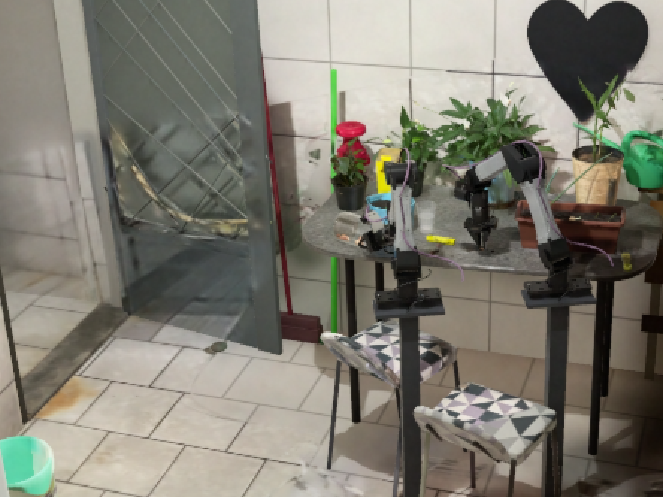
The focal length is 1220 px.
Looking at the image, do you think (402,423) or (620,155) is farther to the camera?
(620,155)

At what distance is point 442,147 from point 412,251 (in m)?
0.883

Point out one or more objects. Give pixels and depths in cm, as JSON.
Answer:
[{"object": "red anthurium", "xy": [351, 185], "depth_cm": 436.0}, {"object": "patterned chair", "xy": [383, 352], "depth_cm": 407.3}, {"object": "peace lily", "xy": [484, 133], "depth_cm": 423.1}, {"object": "beige plant pot", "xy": [602, 190], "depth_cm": 416.1}]

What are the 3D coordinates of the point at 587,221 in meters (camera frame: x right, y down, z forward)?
(0.826, -0.087, 3.912)

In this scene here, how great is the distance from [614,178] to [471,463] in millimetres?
1086

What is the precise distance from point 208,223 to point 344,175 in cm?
76.9

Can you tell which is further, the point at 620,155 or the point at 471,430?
the point at 620,155

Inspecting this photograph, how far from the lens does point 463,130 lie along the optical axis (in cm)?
413.1

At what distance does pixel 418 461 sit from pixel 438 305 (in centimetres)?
56.0

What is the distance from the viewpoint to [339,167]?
168.00 inches

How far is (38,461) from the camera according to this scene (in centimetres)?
410.4

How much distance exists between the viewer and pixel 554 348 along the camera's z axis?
3749mm

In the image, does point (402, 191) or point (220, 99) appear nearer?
point (402, 191)

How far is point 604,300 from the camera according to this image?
402.4cm

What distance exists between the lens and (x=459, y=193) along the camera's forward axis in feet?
12.966

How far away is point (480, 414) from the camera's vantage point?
372.2cm

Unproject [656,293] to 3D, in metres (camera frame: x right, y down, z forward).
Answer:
(1.218, 0.168, 4.551)

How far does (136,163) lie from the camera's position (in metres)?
4.966
